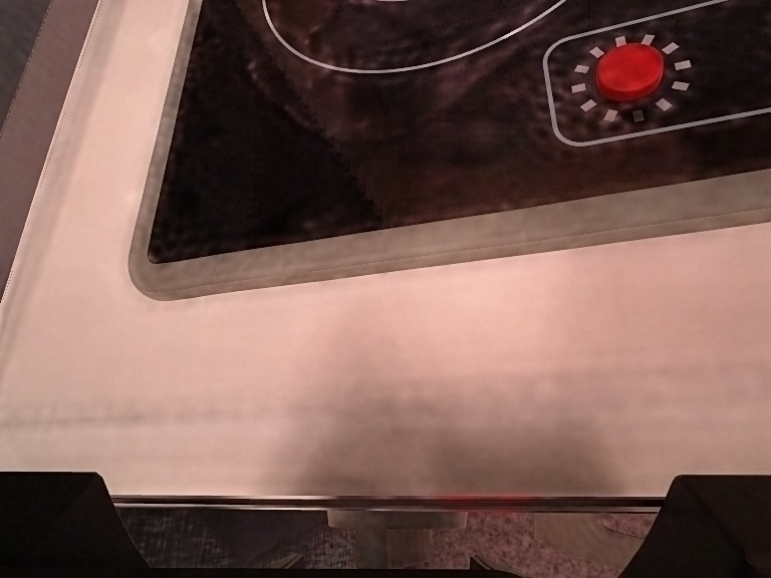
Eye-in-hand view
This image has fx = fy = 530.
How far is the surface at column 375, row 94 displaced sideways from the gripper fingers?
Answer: 0.3cm left
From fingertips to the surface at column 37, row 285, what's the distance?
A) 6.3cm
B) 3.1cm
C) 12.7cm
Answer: C) 12.7cm
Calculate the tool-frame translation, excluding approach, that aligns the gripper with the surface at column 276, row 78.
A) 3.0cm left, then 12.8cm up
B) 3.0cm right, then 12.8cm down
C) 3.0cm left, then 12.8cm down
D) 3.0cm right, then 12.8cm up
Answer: A) 3.0cm left, then 12.8cm up
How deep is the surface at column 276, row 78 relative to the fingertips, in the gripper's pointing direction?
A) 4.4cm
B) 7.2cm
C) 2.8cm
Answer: A) 4.4cm
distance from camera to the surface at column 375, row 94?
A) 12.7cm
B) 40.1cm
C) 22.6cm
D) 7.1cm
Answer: A) 12.7cm
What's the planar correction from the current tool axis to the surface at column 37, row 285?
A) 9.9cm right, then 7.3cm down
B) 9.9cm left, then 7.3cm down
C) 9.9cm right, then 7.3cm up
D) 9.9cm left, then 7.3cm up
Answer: D) 9.9cm left, then 7.3cm up
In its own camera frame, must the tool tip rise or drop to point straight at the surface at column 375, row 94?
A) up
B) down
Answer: A) up
